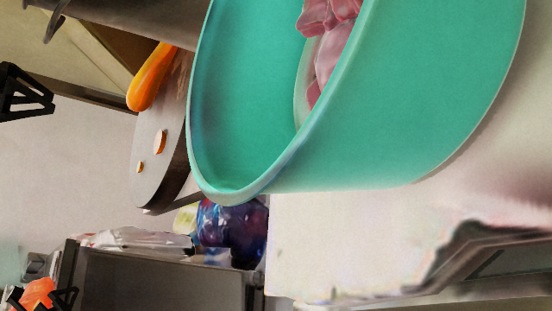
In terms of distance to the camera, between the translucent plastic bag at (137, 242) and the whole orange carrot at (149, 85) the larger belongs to the translucent plastic bag.
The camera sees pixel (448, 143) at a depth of 27 cm.
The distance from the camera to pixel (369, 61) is 22 cm.
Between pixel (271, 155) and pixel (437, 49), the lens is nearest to pixel (437, 49).
